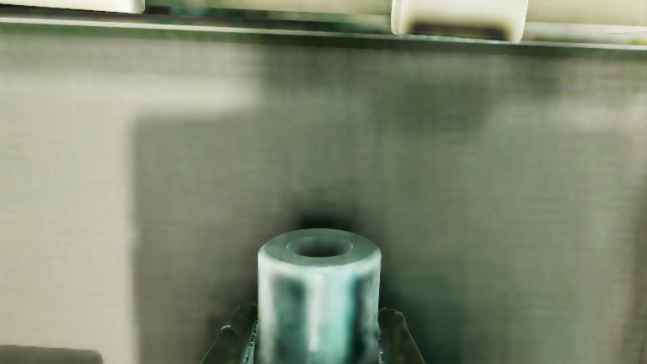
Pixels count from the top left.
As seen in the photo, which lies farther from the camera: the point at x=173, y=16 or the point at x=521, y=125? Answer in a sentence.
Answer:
For the point at x=173, y=16 versus the point at x=521, y=125, the deeper object is the point at x=521, y=125.
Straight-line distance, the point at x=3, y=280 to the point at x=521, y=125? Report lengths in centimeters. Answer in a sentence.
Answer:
A straight line from the point at x=3, y=280 to the point at x=521, y=125 would be 11.9cm long.
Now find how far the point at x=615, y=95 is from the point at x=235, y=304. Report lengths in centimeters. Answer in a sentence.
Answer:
The point at x=235, y=304 and the point at x=615, y=95 sit about 9.2cm from each other.
